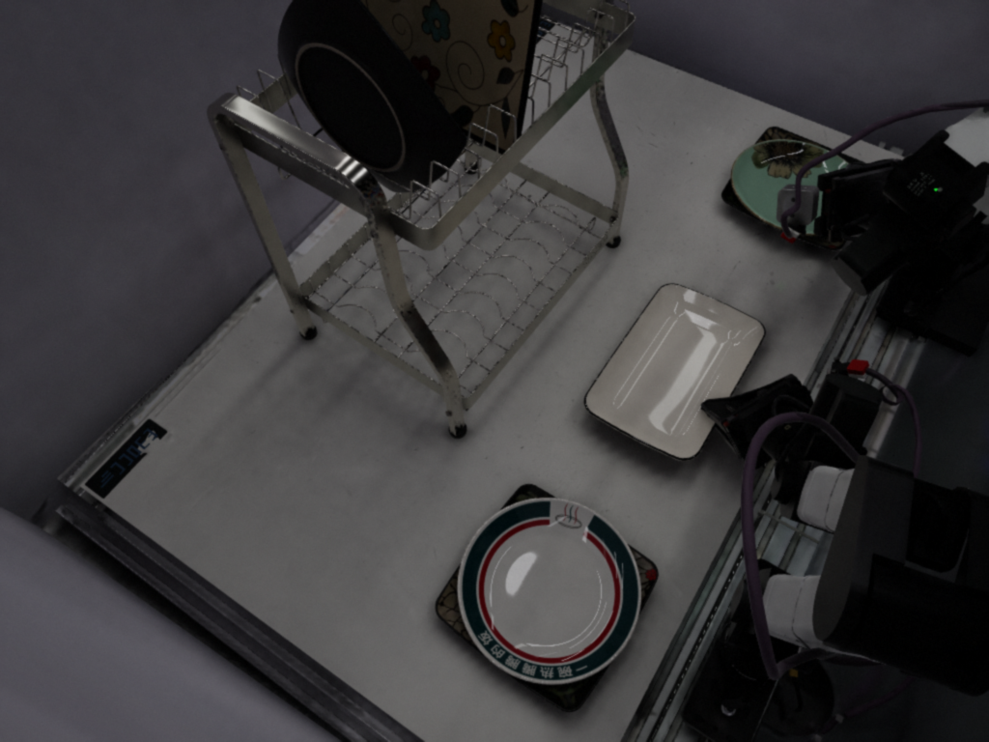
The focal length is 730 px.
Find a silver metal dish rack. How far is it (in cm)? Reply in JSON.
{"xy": [234, 126], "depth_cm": 70.6}
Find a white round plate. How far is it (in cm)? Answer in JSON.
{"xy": [521, 588], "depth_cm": 83.8}
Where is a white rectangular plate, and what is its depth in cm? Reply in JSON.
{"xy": [635, 401], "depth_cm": 94.6}
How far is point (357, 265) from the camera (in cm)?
109.1
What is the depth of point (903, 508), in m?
0.464
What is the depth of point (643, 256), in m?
1.089
